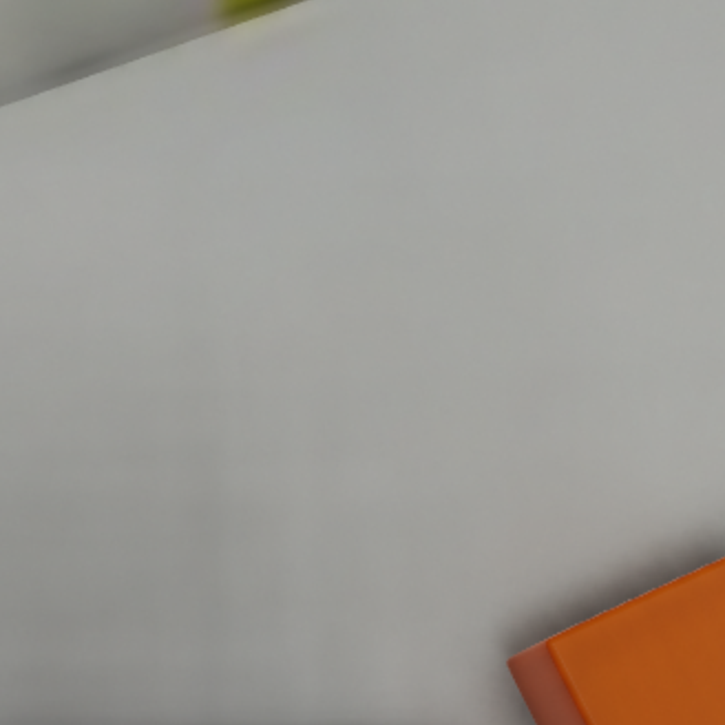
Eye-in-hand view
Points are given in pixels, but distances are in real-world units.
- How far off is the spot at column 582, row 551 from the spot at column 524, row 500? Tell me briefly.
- 0.8 centimetres or so.
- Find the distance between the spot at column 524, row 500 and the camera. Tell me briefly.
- 14.7 centimetres.
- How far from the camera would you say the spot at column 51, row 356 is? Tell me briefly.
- About 14.4 centimetres.
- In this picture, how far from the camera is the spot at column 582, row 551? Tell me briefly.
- About 14.6 centimetres from the camera.
